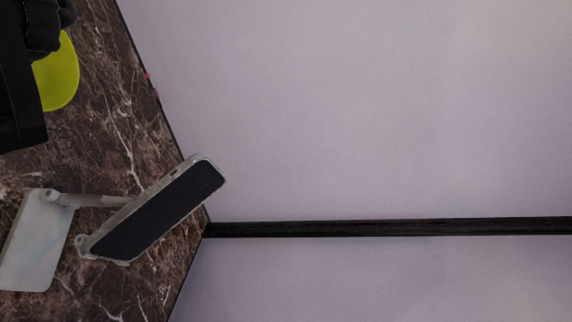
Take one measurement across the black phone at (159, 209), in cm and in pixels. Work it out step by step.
Physical size ≈ 15.4 cm
Edge pixels: (98, 258), (216, 164)
Apparent size = √((216 − 98)² + (258 − 164)²) = 151 px
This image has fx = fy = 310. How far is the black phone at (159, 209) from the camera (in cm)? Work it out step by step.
Depth = focal length × physical size / apparent size = 310 × 15.4 / 151 = 31.6 cm
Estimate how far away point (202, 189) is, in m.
0.361
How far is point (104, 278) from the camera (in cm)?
46.0
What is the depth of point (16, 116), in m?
0.080
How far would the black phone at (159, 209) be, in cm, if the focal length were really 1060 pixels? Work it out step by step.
Depth = focal length × physical size / apparent size = 1060 × 15.4 / 151 = 108.1 cm
